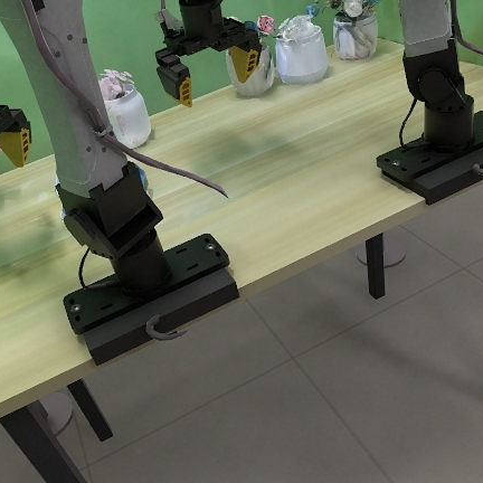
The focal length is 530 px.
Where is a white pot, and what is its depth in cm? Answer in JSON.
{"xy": [311, 54], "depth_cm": 105.6}
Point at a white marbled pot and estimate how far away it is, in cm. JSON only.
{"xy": [349, 37], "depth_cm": 110.4}
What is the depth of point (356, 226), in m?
0.684
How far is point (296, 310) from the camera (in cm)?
162.9
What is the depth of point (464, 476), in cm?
113.4
